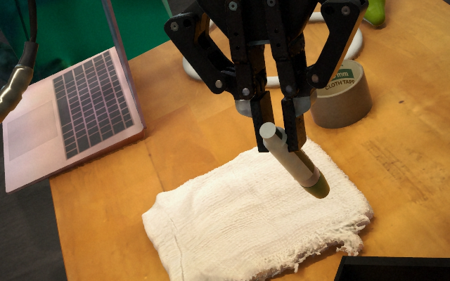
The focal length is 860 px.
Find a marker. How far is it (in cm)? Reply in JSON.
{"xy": [294, 164], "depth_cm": 58.1}
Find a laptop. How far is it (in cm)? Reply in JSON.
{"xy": [65, 123], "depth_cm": 128.8}
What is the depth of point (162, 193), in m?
1.013
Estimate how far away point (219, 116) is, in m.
1.159
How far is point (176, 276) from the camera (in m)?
0.893
